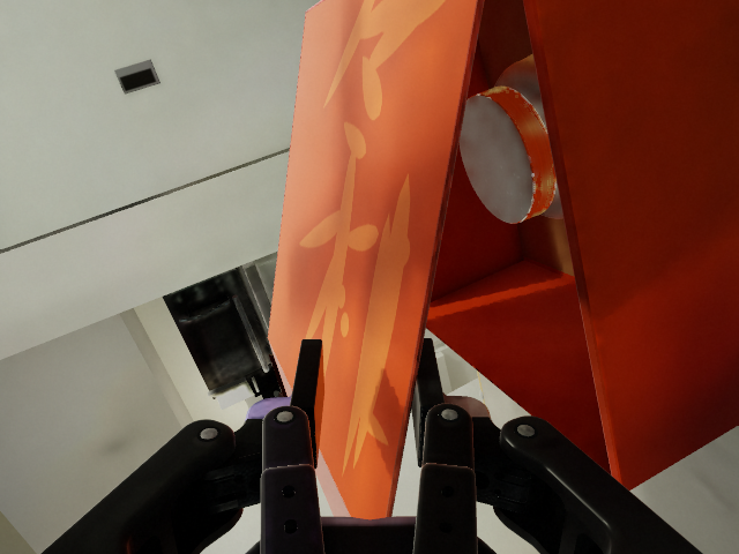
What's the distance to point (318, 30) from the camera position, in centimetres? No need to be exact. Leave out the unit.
30

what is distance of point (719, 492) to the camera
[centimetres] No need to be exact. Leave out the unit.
32

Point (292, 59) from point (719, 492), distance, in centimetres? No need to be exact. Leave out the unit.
167

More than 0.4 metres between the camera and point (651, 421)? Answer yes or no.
no

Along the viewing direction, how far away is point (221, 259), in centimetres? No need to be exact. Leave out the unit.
191

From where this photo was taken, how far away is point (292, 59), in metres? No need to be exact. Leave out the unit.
1.75

